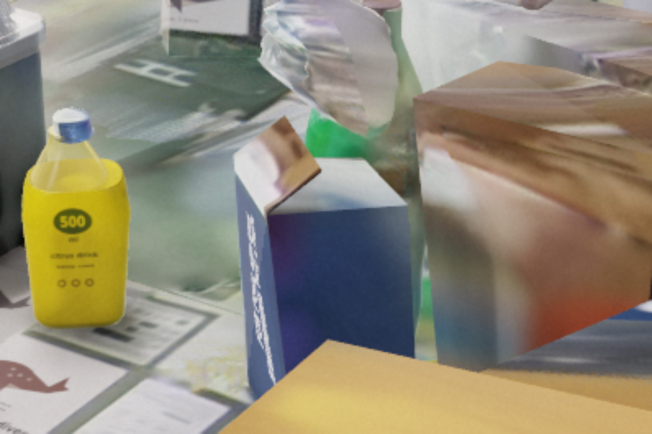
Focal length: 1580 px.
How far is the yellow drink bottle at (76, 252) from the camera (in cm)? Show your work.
Actual size: about 17.5 cm
Edges: (76, 142), (76, 327)
Size in pixels = 327 - 142 = 185 px
Distance = focal length * actual size / size in pixels = 1580 * 17.5 / 185 = 149.5 cm
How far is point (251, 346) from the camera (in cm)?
133.3
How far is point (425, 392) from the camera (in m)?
1.047
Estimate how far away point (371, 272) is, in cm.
124.7
